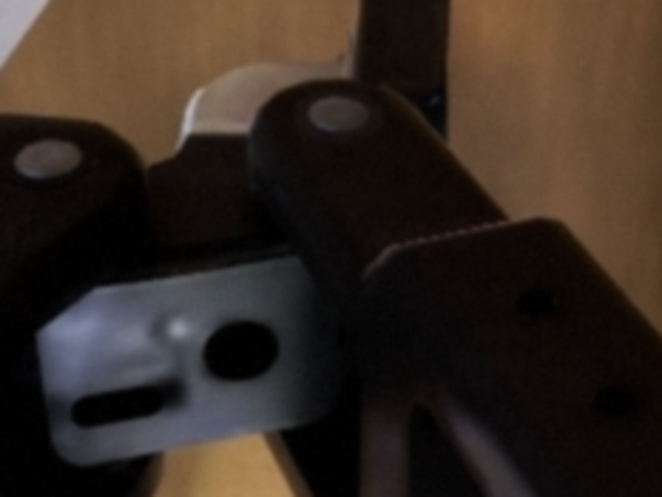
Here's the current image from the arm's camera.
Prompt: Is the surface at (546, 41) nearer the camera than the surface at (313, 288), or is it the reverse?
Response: surface at (313, 288)

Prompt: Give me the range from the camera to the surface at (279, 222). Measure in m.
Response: 0.119

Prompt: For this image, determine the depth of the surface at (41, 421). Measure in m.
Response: 0.123

